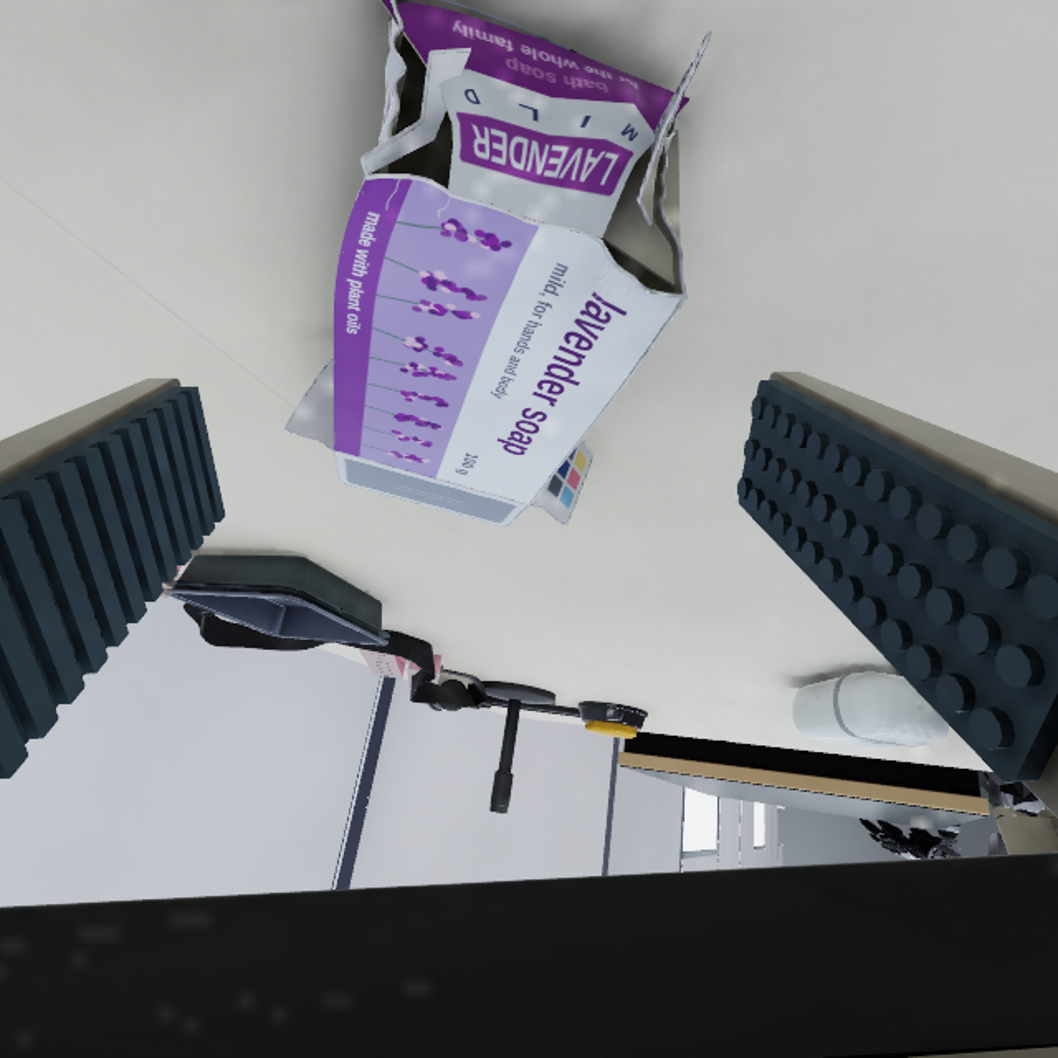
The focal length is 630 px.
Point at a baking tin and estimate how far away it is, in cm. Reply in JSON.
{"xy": [273, 619], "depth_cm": 49.7}
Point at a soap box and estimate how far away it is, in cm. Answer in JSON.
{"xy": [442, 339], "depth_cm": 11.8}
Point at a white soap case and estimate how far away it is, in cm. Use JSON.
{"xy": [817, 716], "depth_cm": 45.6}
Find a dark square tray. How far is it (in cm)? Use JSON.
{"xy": [338, 595], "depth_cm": 41.4}
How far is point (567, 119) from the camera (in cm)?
9.1
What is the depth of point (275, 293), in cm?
16.9
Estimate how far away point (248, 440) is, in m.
0.254
